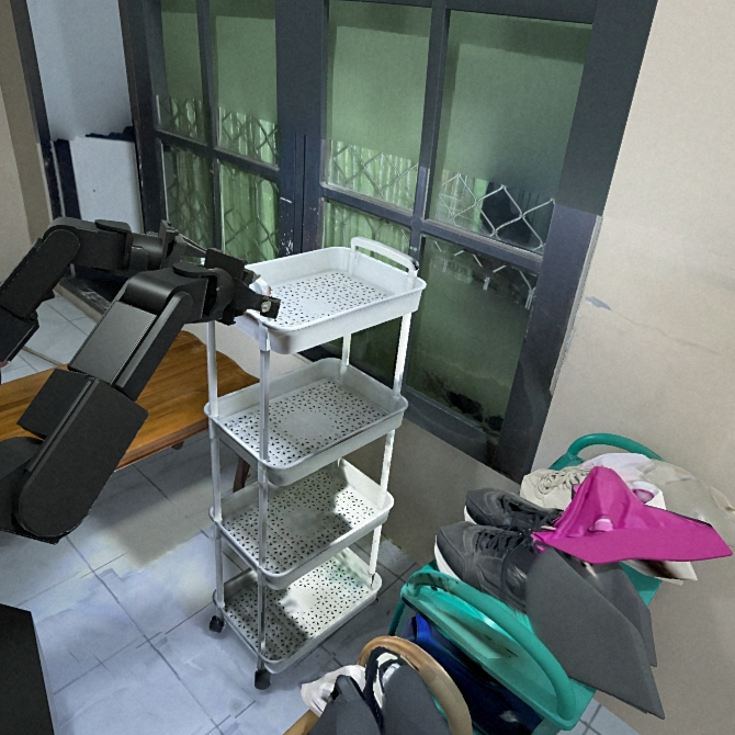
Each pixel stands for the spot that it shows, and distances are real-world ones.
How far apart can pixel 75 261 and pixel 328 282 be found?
524 mm

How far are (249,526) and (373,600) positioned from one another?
429mm

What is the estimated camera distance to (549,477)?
1.065 meters

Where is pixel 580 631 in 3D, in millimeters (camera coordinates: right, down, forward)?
(292, 361, 833)

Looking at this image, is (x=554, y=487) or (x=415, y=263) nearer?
(x=554, y=487)

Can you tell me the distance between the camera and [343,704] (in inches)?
32.37

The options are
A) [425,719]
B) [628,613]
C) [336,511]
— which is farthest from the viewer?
[336,511]

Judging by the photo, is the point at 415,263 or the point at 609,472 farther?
the point at 415,263

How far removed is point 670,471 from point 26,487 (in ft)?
3.333

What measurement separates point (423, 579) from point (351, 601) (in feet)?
2.633

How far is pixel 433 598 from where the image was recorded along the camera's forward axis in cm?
91.9

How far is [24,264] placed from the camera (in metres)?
0.882

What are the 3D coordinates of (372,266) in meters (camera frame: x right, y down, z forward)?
(0.010, -0.218, 1.289)

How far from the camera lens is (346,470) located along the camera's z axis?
158.0cm

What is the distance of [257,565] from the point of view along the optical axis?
4.129 ft

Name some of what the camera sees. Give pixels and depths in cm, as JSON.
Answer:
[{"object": "white plastic storage cart", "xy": [292, 586], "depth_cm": 163.2}, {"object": "brown shoe rack", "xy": [449, 704], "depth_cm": 83.3}, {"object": "green plastic shoe rack", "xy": [510, 662], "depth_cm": 85.5}]

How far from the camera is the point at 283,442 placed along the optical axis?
49.28 inches

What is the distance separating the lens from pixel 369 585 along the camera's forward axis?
164.5cm
